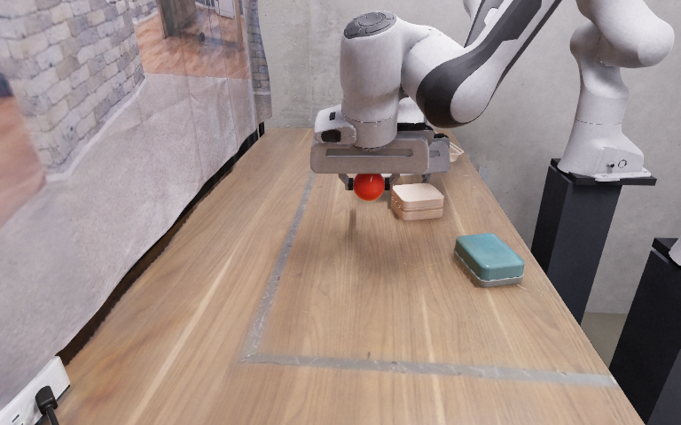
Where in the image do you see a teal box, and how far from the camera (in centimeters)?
(491, 263), 66.6 centimeters

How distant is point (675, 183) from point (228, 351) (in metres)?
1.890

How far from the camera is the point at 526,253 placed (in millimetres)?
776

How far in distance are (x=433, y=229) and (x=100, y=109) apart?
2.073ft

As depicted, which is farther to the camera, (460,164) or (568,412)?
(460,164)

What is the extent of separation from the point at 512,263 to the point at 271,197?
593mm

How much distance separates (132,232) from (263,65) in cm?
94.6

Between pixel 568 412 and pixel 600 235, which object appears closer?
pixel 568 412

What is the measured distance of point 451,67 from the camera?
51.0 centimetres

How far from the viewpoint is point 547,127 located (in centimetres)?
161.3

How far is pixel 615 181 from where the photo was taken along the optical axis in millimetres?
1088

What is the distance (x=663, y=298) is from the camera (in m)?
0.751

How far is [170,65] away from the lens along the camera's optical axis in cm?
77.5

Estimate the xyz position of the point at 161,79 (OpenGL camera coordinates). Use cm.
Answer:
(-32.3, 24.1, -74.6)

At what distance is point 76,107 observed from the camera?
53.3 cm

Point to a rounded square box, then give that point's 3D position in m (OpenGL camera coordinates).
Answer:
[423,207], at (0.180, 0.011, -0.894)

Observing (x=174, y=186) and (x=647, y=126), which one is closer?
(x=174, y=186)

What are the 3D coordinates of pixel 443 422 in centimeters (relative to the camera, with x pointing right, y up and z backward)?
(11.4, -23.2, -45.4)

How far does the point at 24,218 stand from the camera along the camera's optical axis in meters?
0.446
